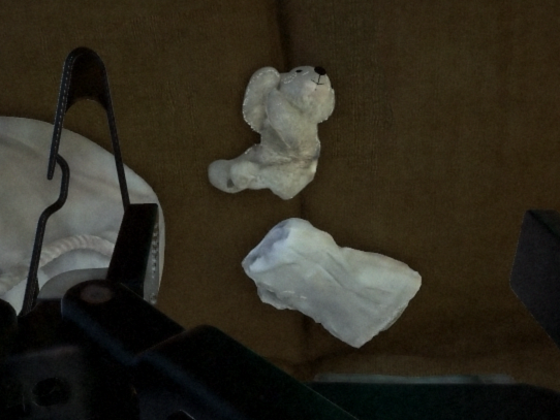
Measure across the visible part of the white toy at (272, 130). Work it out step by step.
Real size ≈ 14.5 cm
Endpoints: (256, 189), (290, 70)
Size in the image = √((290 − 256)² + (189 − 70)²) = 124 px
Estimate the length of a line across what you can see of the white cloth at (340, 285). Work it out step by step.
Real size ≈ 19.8 cm
Endpoints: (258, 245), (400, 315)
Size in the image = √((400 − 258)² + (315 − 245)²) = 158 px
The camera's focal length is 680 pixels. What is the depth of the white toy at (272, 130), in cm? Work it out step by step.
Distance = focal length × real size ÷ size in the image = 680 × 14.5 ÷ 124 = 79.5 cm
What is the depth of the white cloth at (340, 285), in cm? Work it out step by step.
Distance = focal length × real size ÷ size in the image = 680 × 19.8 ÷ 158 = 85.2 cm
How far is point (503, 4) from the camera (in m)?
0.72
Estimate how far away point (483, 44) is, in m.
0.74
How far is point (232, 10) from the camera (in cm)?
78.3
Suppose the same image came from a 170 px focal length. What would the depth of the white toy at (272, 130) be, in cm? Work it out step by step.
Distance = focal length × real size ÷ size in the image = 170 × 14.5 ÷ 124 = 19.9 cm
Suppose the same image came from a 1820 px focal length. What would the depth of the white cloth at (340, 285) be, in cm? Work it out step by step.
Distance = focal length × real size ÷ size in the image = 1820 × 19.8 ÷ 158 = 228.1 cm
